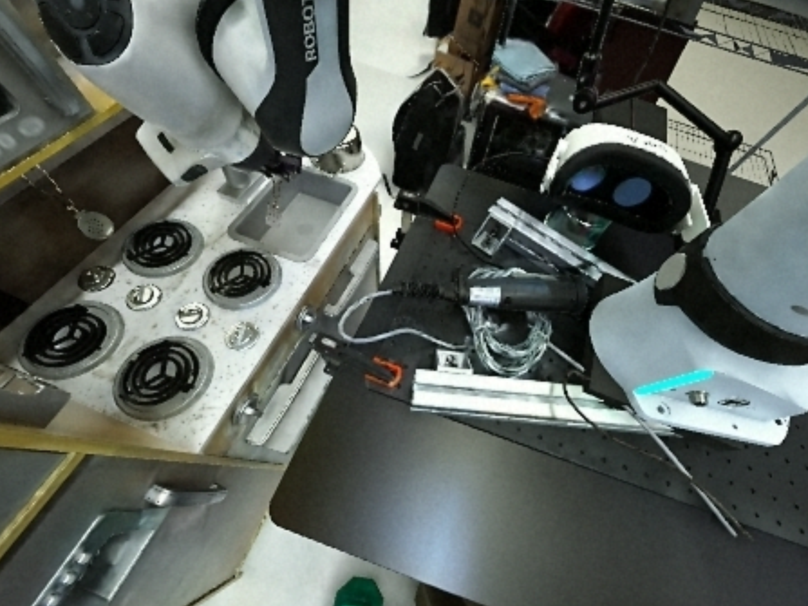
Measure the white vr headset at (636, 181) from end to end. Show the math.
Actual size ≈ 20.6 cm
Endpoints: (553, 153), (702, 204)
Size in the image = √((702 - 553)² + (204 - 153)²) = 157 px
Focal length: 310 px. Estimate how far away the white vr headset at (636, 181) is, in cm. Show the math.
Depth = focal length × actual size / size in the image = 310 × 20.6 / 157 = 40.7 cm
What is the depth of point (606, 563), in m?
0.322
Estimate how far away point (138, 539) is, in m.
0.415
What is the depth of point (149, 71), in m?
0.232
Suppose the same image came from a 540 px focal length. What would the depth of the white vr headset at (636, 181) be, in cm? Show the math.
Depth = focal length × actual size / size in the image = 540 × 20.6 / 157 = 70.9 cm
